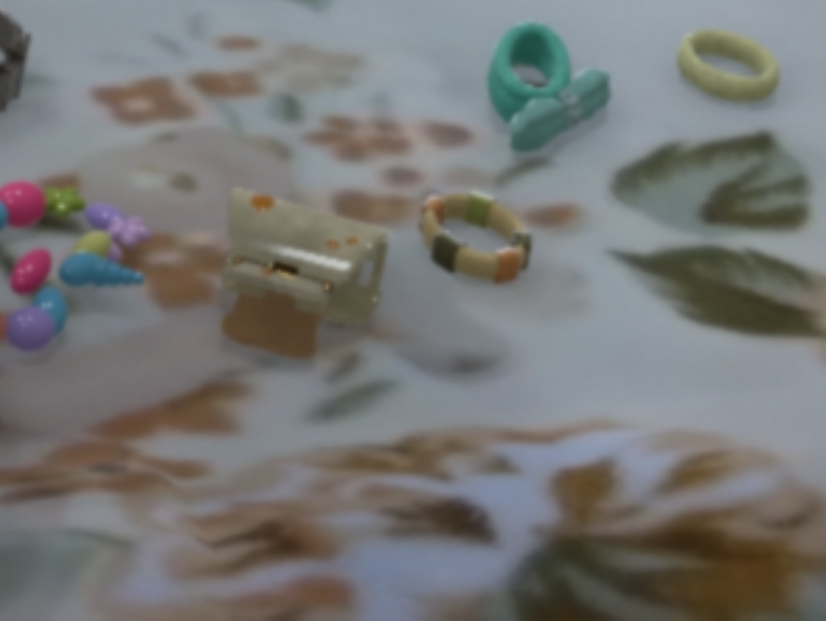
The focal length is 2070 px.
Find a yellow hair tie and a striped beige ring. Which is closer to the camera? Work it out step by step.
Yellow hair tie: at (692, 49), depth: about 62.8 cm
Striped beige ring: at (476, 209), depth: about 54.0 cm
Comparison: 54.0 < 62.8
Closer: striped beige ring
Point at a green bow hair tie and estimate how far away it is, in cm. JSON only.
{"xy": [552, 116], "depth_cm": 57.7}
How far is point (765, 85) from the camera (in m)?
0.617
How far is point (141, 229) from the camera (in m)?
0.507
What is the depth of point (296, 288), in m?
0.472
